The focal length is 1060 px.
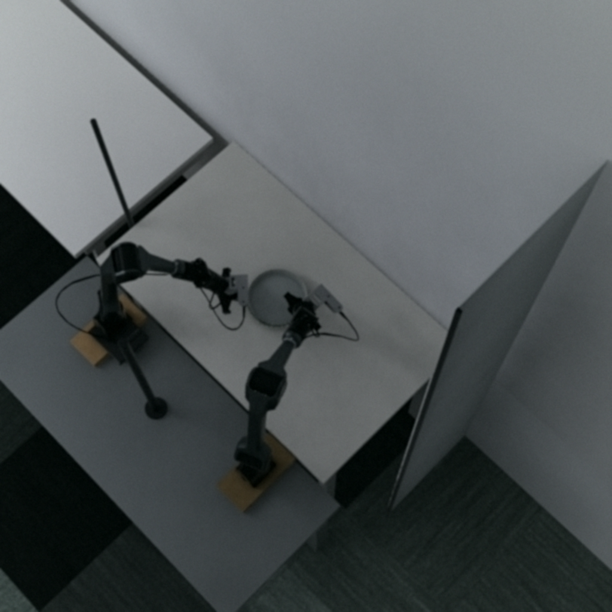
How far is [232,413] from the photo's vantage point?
317.4 cm

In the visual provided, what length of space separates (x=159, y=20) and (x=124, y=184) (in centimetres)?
54.3

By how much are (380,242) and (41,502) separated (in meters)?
1.600

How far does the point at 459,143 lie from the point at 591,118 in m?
0.468

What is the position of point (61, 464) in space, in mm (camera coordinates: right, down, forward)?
(-884, 574, 3822)

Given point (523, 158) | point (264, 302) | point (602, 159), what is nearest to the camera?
point (602, 159)

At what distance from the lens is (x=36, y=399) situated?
3195mm

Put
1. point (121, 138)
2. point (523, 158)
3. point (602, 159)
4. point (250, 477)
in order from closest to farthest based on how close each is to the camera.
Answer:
point (602, 159), point (523, 158), point (250, 477), point (121, 138)

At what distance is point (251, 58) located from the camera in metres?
2.891

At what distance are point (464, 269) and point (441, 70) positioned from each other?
2.447 feet

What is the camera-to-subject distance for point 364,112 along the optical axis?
8.532 ft

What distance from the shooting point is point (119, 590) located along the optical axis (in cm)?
365.7

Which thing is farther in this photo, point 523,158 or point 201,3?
point 201,3

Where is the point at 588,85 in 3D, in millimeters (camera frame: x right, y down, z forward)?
(497, -388, 1853)

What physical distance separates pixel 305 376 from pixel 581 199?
1.319 m

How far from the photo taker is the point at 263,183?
134.56 inches

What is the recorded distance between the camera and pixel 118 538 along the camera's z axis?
12.214ft

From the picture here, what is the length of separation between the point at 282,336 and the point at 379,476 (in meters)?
1.112

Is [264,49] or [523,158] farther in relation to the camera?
[264,49]

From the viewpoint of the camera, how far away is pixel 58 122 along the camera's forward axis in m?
3.519

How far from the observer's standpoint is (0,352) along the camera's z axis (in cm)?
325.1

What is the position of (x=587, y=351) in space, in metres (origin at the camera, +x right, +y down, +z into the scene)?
(0.693, 0.111, 2.601)

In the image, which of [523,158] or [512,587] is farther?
[512,587]
